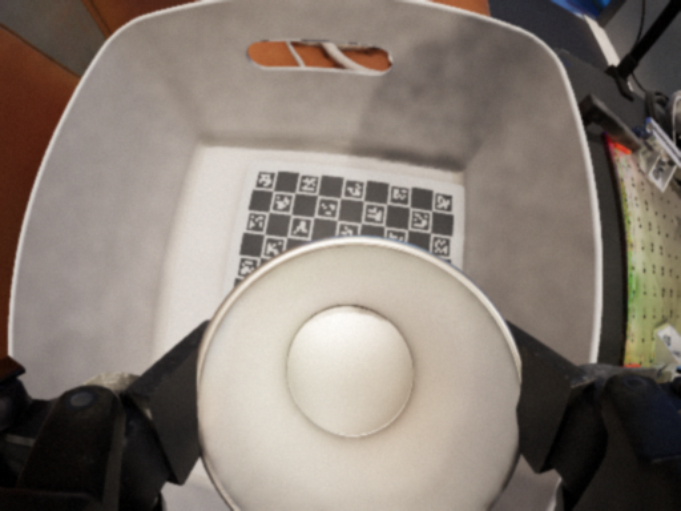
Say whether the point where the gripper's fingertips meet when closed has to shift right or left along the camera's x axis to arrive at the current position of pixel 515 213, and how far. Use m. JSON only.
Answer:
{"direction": "right", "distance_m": 0.104}

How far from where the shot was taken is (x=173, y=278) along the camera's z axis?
0.829ft

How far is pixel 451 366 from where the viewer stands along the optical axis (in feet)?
0.270

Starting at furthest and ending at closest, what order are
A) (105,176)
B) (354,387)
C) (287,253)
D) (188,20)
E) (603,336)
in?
(603,336) → (105,176) → (188,20) → (354,387) → (287,253)

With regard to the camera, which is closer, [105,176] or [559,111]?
[559,111]

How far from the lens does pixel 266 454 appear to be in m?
0.068

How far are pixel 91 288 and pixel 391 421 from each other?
0.682ft

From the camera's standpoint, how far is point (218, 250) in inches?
10.21

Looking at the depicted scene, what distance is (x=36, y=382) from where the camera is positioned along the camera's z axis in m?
0.105

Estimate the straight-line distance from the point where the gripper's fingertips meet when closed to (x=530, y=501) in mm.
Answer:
124

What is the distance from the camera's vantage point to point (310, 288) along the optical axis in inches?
3.28

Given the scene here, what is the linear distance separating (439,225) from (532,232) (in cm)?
10.5

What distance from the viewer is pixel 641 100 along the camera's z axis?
0.269 m

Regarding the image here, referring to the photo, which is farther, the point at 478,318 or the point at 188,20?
the point at 188,20

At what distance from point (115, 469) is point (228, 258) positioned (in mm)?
250

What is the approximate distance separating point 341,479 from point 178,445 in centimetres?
5.7

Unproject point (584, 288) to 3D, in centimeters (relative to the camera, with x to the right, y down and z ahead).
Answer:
(10.5, 1.4, 9.9)

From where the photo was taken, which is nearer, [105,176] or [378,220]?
[105,176]

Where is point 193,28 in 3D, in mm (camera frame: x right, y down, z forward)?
(-97, -150, 142)

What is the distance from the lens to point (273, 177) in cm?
25.7

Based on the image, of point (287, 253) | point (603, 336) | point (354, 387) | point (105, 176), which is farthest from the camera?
point (603, 336)

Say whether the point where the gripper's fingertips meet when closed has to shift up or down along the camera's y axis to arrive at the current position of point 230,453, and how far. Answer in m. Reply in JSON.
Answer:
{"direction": "down", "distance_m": 0.018}

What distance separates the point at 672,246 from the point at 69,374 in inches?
24.60

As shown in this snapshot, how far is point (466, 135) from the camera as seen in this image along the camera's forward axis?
0.223 meters

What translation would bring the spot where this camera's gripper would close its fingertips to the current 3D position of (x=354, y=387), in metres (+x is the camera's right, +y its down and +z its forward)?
(0.000, 0.025, 0.031)

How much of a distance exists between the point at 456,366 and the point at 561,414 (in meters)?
0.043

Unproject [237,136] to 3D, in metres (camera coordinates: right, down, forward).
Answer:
(-0.103, -0.119, 0.271)
